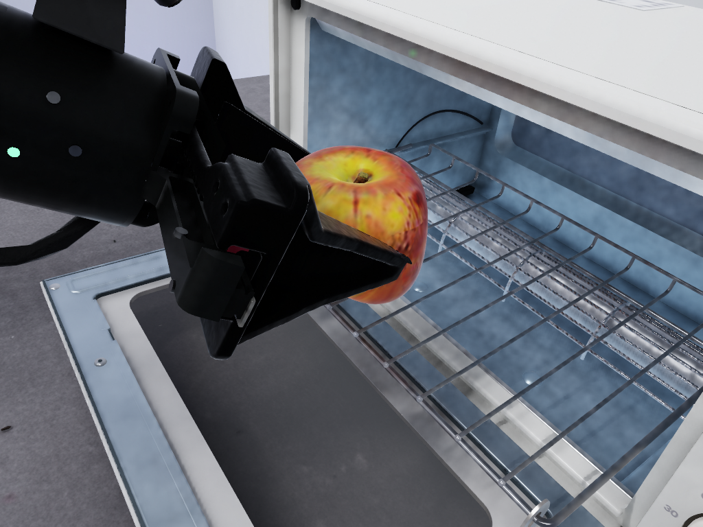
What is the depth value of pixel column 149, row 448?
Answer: 9.4 inches
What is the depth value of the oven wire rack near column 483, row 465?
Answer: 8.1 inches
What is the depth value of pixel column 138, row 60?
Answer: 6.9 inches
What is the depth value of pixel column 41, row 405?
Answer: 12.0 inches
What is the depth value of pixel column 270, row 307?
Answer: 7.2 inches
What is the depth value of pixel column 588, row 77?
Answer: 7.3 inches
